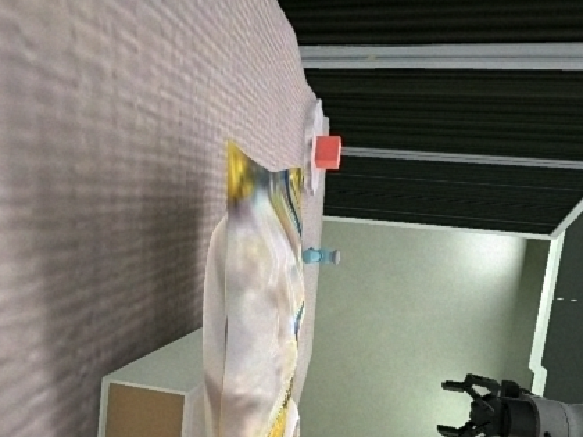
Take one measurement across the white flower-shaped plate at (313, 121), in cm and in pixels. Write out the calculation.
Physical size ~ 17.5 cm
Opposite edges: (310, 195), (315, 100)
Size in pixels = sqrt((315 - 310)**2 + (195 - 100)**2) = 95 px
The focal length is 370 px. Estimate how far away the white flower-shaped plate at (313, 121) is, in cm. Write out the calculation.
Distance from the camera = focal length * physical size / size in pixels = 370 * 17.5 / 95 = 68.2 cm
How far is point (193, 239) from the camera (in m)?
0.242
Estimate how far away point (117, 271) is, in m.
0.166
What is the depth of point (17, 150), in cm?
11.2
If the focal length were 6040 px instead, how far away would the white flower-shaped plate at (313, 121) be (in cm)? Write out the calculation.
Distance from the camera = focal length * physical size / size in pixels = 6040 * 17.5 / 95 = 1112.6 cm
